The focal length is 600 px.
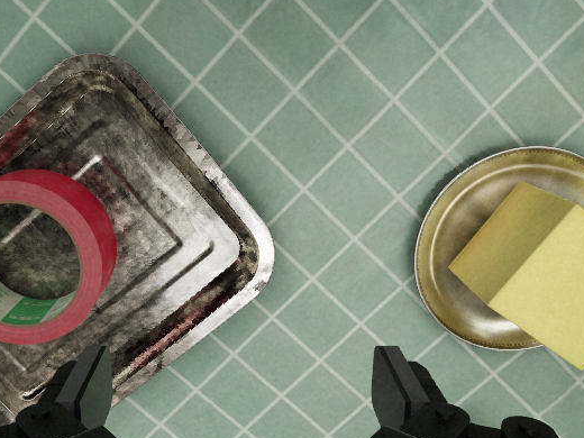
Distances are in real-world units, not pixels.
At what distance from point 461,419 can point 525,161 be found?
27.8 cm

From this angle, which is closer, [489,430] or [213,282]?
[489,430]

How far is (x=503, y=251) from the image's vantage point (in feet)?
1.186

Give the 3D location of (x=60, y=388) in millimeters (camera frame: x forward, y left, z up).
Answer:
(165, 66, -48)

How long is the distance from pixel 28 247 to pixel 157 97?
135 mm

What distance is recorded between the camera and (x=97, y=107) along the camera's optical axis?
14.43 inches

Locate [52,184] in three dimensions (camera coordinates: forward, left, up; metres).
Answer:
(0.343, 0.141, 0.020)

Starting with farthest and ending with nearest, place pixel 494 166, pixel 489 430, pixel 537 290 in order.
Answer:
pixel 494 166, pixel 537 290, pixel 489 430

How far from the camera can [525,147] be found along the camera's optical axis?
0.382m

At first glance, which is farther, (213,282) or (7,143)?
(213,282)

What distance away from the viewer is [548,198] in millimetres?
356

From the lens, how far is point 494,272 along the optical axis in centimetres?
35.5

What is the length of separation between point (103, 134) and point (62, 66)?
0.047 meters

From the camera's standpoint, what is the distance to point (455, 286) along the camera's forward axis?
413 mm

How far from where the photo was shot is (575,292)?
34.2cm

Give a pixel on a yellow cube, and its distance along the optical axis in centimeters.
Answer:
(538, 251), 33.5 centimeters

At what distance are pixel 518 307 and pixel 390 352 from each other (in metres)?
0.182

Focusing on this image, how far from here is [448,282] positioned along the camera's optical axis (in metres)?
0.412
